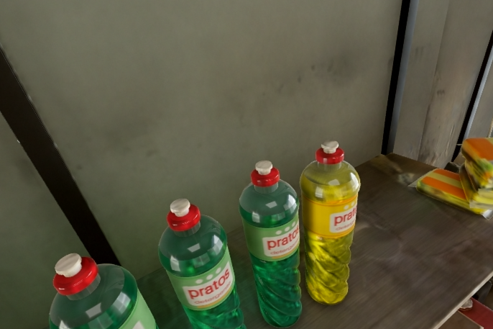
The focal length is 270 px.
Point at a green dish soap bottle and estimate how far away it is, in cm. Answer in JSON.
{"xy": [111, 312], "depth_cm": 19.2}
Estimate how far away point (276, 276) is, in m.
0.303
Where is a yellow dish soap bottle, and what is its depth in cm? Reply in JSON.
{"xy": [320, 228], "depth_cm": 30.4}
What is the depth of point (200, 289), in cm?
23.8
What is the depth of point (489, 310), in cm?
101.7
